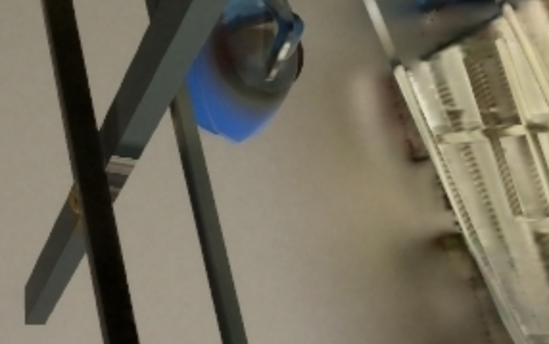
[INFO] camera range to the whitish slatted rack at pixel <452, 191>: 2.71 metres
[INFO] measured depth of the spot at pixel <494, 127>: 2.81 metres
[INFO] Distance (the whitish slatted rack at pixel <452, 191>, the spot at pixel <271, 47>): 0.63 metres
[INFO] farther from lens, the spot at pixel <71, 60> or the spot at pixel <250, 123>: The spot at pixel <250, 123>
